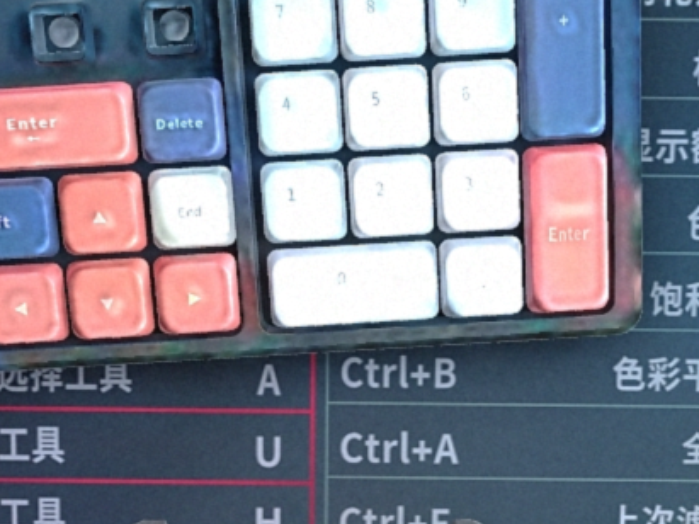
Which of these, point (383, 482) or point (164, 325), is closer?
point (164, 325)

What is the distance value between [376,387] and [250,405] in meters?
0.030

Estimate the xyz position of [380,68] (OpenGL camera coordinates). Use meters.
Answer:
(0.006, 0.040, -0.249)

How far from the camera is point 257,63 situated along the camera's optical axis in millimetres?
250

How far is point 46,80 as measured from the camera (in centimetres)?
25.5

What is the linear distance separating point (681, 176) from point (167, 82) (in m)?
0.118

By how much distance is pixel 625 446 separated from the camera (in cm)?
27.9

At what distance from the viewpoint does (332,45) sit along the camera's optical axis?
246mm

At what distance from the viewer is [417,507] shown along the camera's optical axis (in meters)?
0.281

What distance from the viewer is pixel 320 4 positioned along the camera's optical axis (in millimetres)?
244

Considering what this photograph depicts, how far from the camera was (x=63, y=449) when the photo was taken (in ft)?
0.918

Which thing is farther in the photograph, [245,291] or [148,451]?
[148,451]

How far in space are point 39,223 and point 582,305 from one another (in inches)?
4.62

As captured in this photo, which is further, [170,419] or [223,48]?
[170,419]

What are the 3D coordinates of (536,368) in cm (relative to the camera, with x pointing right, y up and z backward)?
(4.4, -2.5, -27.8)

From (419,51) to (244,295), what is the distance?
0.064 metres

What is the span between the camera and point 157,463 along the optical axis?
0.919 feet

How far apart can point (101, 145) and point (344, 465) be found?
94 millimetres

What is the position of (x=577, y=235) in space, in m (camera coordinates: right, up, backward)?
(0.049, 0.006, -0.254)

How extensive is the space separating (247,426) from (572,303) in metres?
0.081

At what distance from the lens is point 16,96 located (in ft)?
0.811
